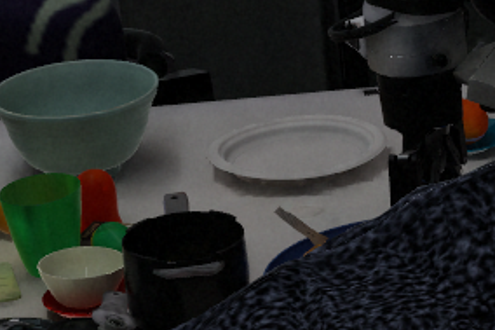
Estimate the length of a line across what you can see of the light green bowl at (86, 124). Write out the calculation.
Actual span ≈ 14.4 cm
Opposite edges: (0, 117), (147, 117)
Span in the image = 147 − 0 = 147 px
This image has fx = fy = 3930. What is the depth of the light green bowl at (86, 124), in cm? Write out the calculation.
Distance from the camera = focal length × actual span ÷ span in the image = 3930 × 14.4 ÷ 147 = 385.0 cm
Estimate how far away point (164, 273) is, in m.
3.444
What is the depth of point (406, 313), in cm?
314.0
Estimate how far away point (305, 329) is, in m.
3.188
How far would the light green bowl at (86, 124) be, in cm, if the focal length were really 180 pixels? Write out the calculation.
Distance from the camera = focal length × actual span ÷ span in the image = 180 × 14.4 ÷ 147 = 17.6 cm
